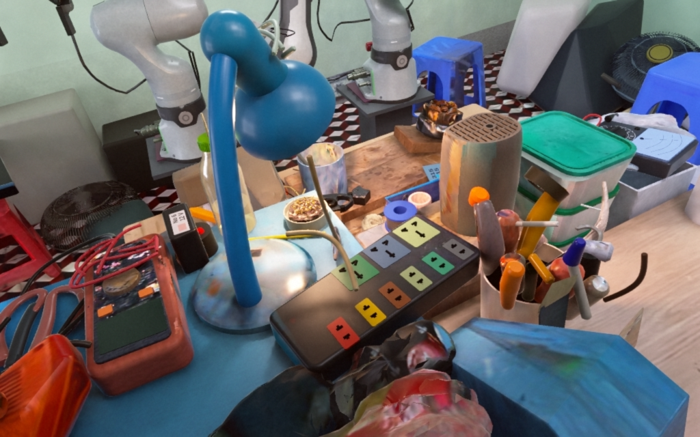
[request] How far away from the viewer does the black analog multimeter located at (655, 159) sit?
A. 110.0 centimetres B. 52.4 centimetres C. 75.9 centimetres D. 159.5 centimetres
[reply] C.
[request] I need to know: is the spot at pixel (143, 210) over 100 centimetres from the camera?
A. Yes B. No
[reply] A.
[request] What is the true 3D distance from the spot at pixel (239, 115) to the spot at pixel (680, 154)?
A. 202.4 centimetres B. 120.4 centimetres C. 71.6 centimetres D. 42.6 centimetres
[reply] C.
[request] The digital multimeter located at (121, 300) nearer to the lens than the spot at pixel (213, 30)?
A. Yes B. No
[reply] B.
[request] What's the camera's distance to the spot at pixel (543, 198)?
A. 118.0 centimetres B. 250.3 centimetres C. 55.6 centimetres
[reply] C.
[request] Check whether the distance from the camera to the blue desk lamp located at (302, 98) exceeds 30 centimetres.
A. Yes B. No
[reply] A.
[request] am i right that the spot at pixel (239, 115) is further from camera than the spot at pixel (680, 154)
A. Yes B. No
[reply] B.
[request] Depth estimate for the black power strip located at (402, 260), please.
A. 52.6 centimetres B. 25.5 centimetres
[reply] A.
